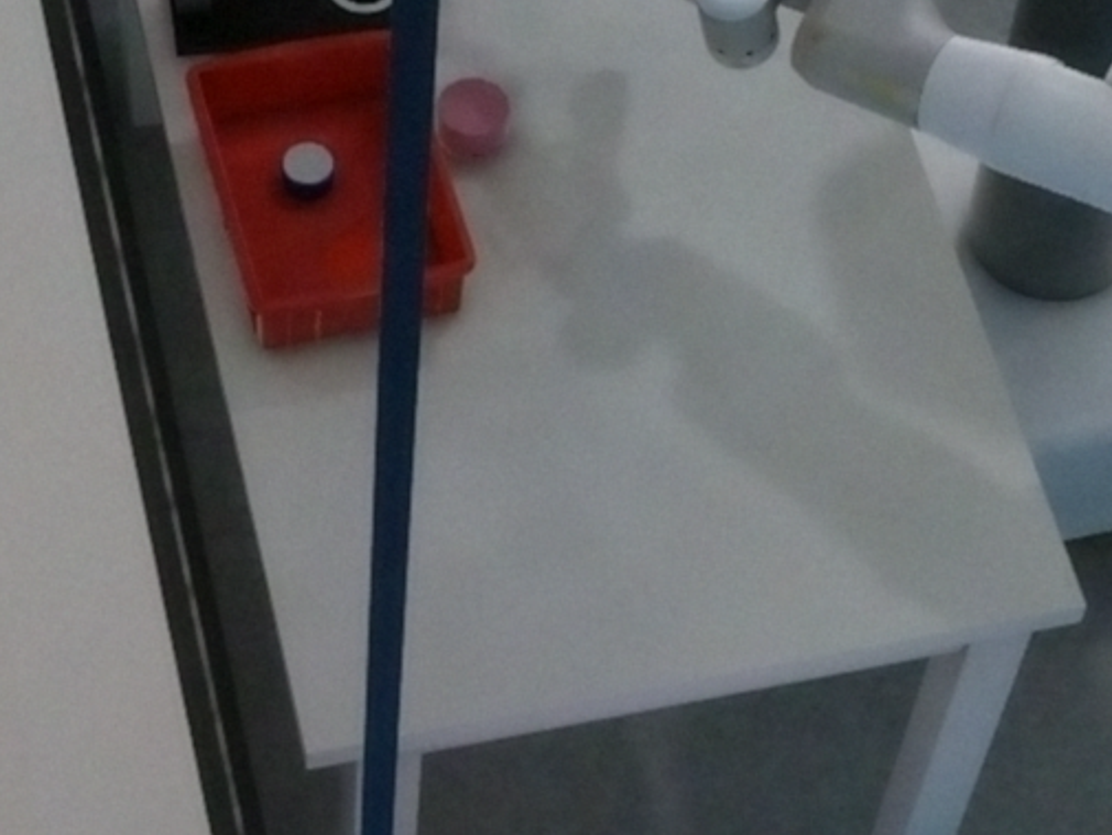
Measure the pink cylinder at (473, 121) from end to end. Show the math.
True size ≈ 6.5 cm
Opposite edges: (473, 77), (473, 155)
Size in pixels = 155 - 77 = 78 px
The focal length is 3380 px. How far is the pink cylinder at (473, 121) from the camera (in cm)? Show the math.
Distance = focal length × true size / size in pixels = 3380 × 6.5 / 78 = 281.7 cm
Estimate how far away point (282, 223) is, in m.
2.690
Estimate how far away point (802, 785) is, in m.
3.282
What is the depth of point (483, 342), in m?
2.649
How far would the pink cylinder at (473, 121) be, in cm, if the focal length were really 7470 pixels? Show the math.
Distance = focal length × true size / size in pixels = 7470 × 6.5 / 78 = 622.5 cm
